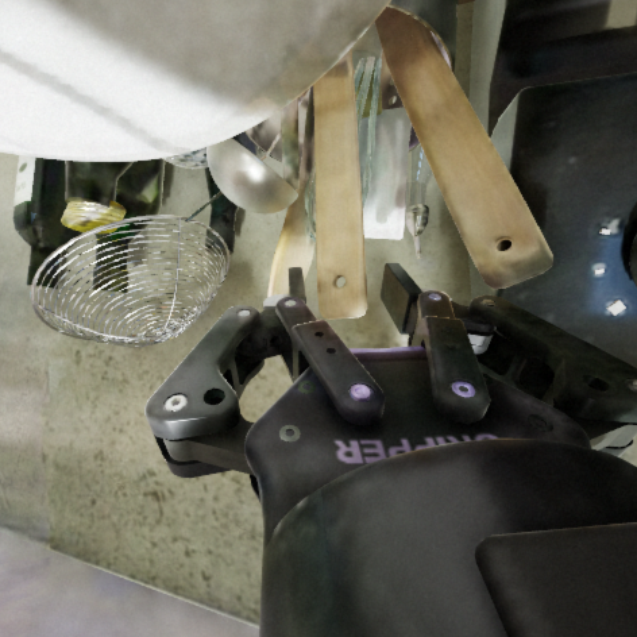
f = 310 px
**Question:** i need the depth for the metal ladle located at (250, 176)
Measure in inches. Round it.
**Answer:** 6 inches

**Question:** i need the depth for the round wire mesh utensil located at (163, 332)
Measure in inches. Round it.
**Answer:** 9 inches

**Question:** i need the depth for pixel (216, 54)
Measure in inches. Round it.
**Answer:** 3 inches

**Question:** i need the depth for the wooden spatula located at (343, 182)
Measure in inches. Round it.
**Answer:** 7 inches

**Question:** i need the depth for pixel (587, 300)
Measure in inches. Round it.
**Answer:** 6 inches

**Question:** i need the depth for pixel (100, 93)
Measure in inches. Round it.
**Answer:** 3 inches

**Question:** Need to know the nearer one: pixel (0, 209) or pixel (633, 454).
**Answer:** pixel (633, 454)

